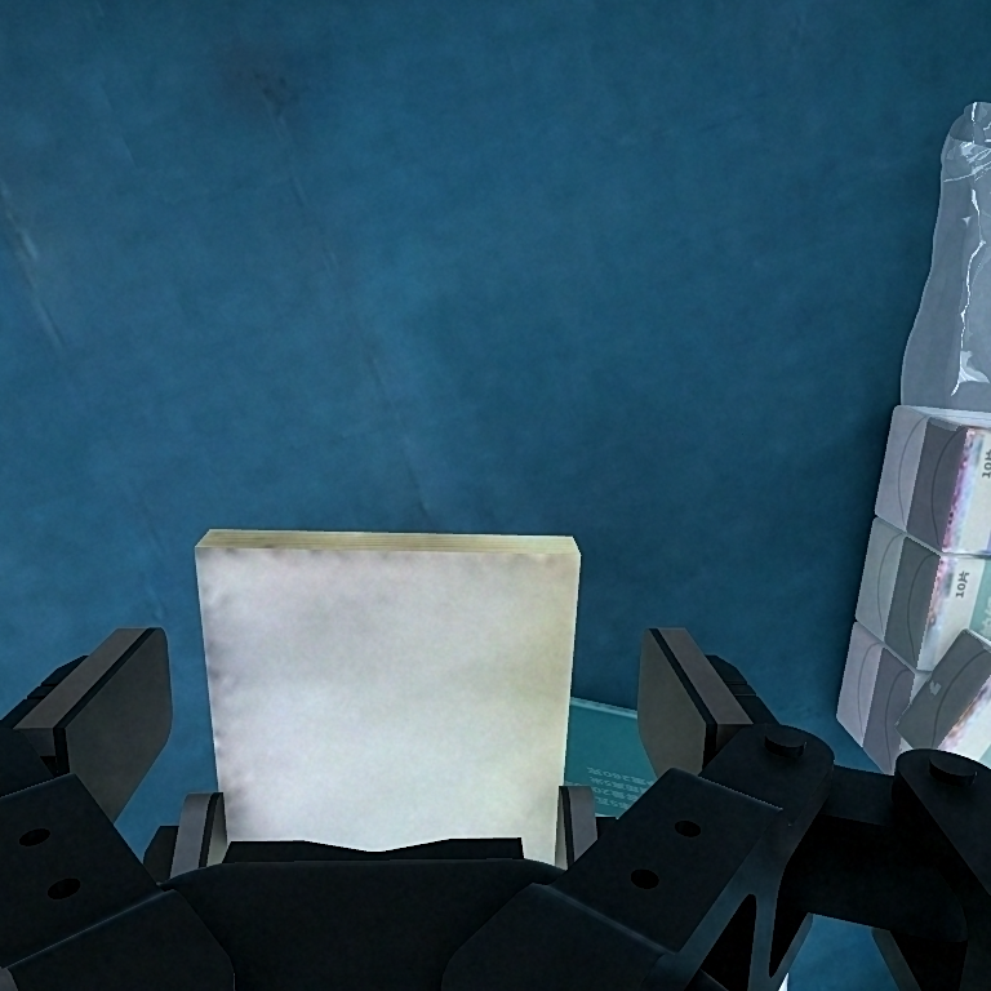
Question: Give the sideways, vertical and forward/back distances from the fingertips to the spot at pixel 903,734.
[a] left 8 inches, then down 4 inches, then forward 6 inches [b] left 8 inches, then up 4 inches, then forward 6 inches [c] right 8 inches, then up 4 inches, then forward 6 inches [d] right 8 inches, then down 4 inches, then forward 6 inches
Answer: d

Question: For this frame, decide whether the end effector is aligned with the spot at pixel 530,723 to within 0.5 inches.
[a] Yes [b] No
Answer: b

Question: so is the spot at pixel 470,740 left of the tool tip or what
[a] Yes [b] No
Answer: b

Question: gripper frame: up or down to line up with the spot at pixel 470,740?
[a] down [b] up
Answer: a

